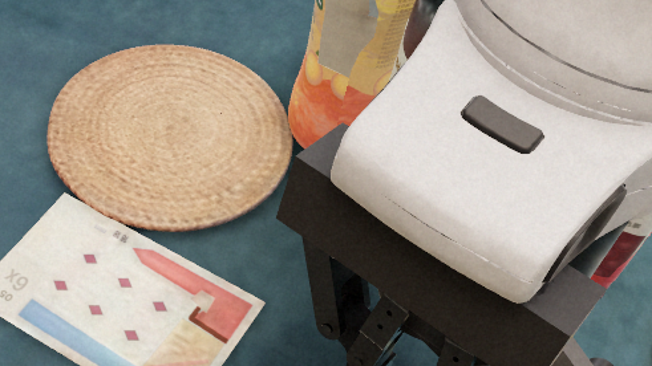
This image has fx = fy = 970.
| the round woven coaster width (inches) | 6.1 |
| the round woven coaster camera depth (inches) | 24.0 |
